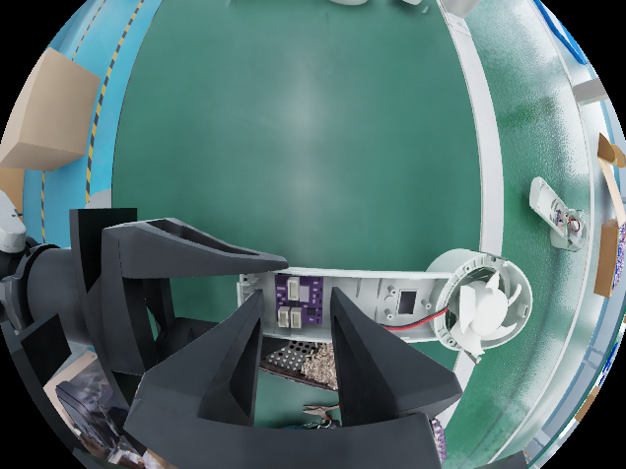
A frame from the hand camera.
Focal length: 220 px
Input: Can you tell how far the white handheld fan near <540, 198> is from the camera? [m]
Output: Maybe 0.177 m.
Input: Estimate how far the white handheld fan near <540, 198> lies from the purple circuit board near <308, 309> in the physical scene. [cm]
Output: It's about 30.9 cm.
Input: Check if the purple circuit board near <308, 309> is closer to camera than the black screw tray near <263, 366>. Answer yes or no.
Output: Yes.
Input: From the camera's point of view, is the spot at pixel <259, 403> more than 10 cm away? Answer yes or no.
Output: Yes.
